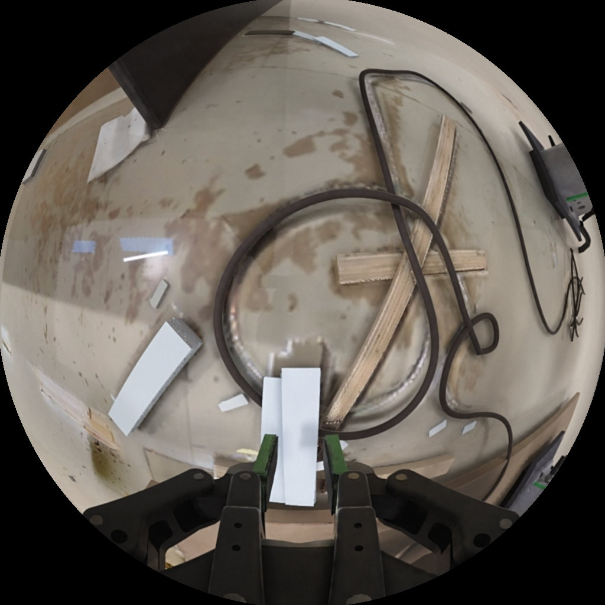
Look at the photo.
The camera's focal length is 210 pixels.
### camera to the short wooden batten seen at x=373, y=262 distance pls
~5.9 inches

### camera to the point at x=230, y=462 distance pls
~5.6 inches

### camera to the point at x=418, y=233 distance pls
~5.8 inches

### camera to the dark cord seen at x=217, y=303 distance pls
~5.5 inches

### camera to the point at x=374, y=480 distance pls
~2.5 inches

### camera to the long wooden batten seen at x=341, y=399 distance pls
~5.8 inches

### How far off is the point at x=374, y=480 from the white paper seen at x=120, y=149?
~13.7 inches

